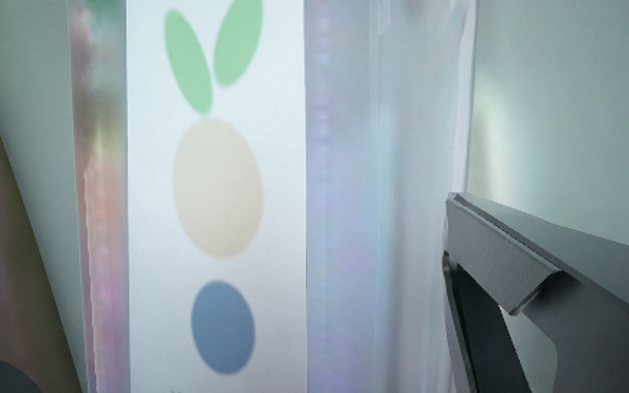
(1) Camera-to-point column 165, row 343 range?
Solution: ~148 millimeters.
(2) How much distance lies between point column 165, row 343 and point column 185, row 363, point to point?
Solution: ~5 millimeters.
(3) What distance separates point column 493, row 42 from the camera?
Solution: ~178 millimeters.
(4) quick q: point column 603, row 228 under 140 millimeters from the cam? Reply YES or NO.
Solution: NO.
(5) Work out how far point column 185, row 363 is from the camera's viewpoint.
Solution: ~148 millimeters.
